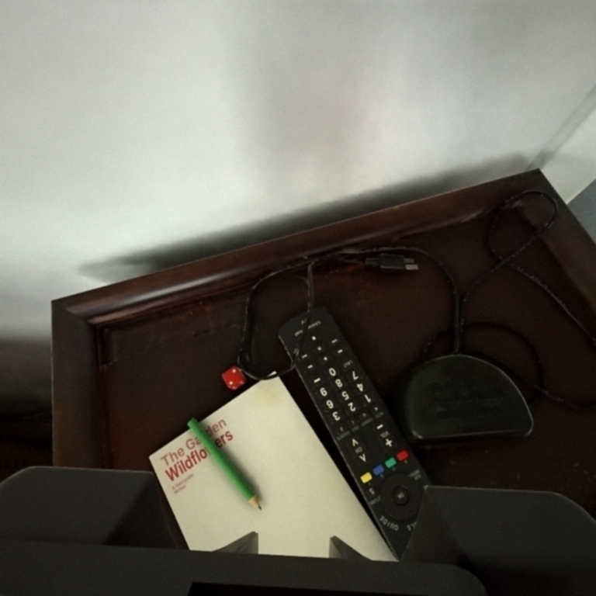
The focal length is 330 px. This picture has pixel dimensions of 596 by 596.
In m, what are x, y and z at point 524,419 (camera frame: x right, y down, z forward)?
(0.168, 0.090, 0.246)

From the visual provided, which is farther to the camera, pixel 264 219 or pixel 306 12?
pixel 264 219

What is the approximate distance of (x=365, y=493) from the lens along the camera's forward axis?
0.801 feet

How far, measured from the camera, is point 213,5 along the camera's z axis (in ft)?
0.589

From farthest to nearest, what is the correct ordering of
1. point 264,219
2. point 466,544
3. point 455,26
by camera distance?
point 264,219, point 455,26, point 466,544

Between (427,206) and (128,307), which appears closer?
(128,307)

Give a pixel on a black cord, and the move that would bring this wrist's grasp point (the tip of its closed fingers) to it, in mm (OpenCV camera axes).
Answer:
(493, 359), offset (167, -47, 148)

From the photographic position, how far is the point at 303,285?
13.17 inches

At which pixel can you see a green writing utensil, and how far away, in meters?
(233,476), 0.258 meters

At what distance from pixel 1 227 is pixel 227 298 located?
0.624 feet

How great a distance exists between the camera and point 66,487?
1.67 inches

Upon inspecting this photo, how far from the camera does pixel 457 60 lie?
0.254 metres

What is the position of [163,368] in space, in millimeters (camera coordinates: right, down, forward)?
(-124, 65, 307)

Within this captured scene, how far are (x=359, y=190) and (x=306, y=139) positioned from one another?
10.5cm

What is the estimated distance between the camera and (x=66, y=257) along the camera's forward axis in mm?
324

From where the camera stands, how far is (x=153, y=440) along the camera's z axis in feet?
0.932

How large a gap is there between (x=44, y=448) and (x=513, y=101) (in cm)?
87.7

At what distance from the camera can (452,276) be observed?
13.14 inches

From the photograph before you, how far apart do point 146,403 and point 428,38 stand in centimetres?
36.1
